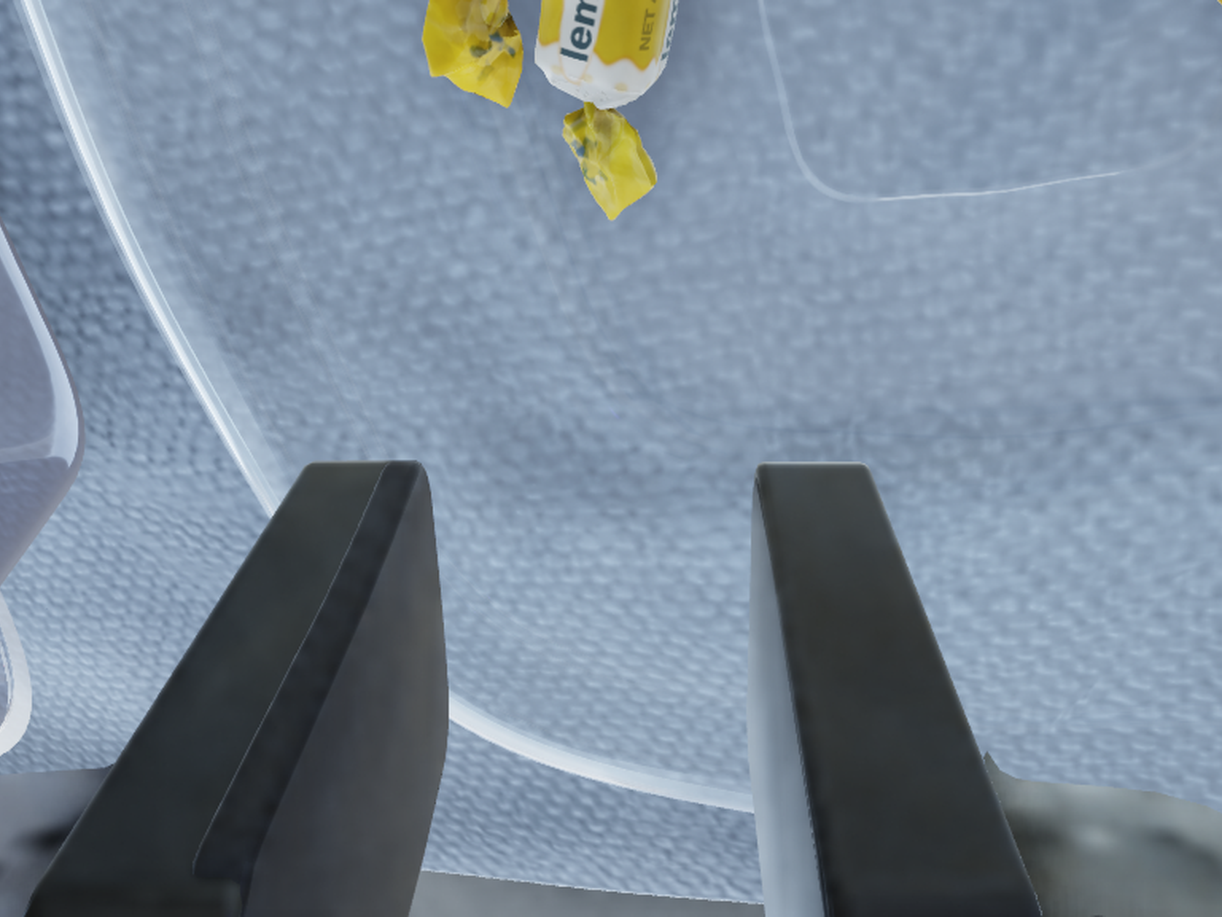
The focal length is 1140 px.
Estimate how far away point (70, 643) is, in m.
0.26
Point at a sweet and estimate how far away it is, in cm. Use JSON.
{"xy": [492, 59], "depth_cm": 14.3}
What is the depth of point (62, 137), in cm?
17.9
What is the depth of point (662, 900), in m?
0.27
